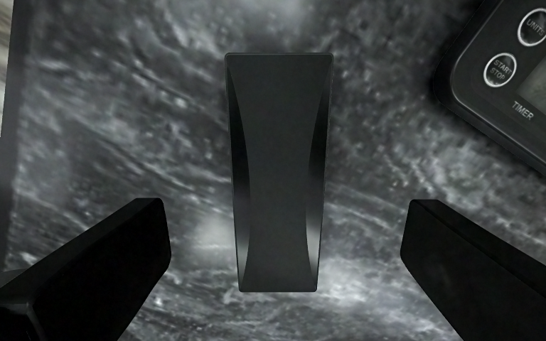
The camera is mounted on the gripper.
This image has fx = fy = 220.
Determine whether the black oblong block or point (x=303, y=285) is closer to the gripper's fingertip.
the black oblong block

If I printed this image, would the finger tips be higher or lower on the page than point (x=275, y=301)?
higher

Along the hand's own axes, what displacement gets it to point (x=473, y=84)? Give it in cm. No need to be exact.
right: 9 centimeters / up: 5 centimeters / forward: 4 centimeters

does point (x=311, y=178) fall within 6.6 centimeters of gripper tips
yes

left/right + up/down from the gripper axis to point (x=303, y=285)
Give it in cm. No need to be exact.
right: 1 centimeter / down: 6 centimeters

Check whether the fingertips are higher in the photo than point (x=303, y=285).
yes

